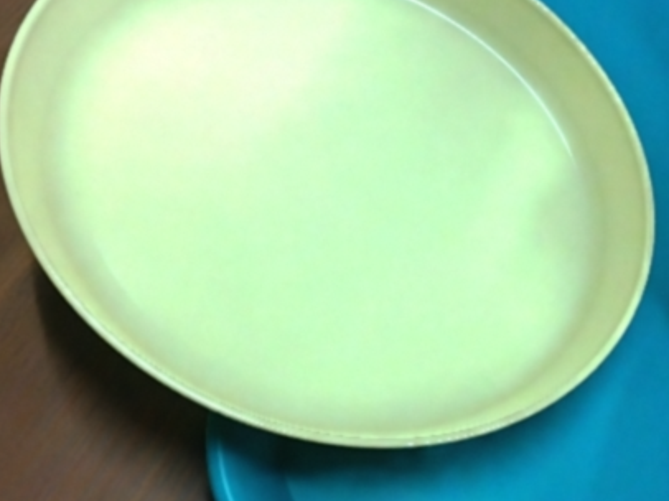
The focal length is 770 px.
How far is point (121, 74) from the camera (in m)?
0.225
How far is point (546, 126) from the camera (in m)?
0.264
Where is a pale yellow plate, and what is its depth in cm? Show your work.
Pixel: (297, 183)
Edge pixels: (5, 182), (650, 182)
Size in the image = 650 − 5 = 645 px
True size ≈ 18.4 cm
Distance = focal length × true size / size in the image = 770 × 18.4 / 645 = 22.0 cm
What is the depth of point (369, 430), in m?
0.194
